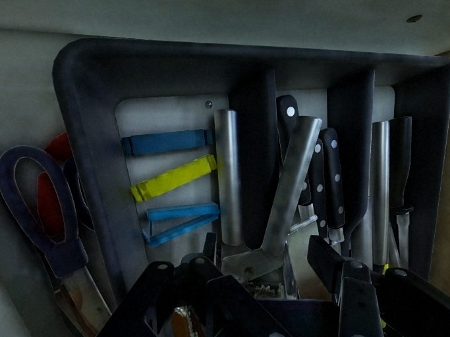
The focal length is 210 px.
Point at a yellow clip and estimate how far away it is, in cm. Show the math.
Position in the image: (161, 185)
Opposite edges: (133, 195), (215, 161)
Size in pixels = √((215 - 133)² + (195 - 161)²) = 89 px
Physical size ≈ 6.3 cm
Distance = focal length · physical size / size in pixels = 210 · 6.3 / 89 = 14.9 cm
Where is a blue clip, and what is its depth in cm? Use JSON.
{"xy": [182, 210], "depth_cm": 15.9}
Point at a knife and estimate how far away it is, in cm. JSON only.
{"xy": [331, 183], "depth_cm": 20.8}
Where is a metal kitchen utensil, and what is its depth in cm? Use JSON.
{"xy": [255, 270], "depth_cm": 16.8}
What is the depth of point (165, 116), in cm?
15.4
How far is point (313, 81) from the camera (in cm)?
17.9
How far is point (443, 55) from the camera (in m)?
0.241
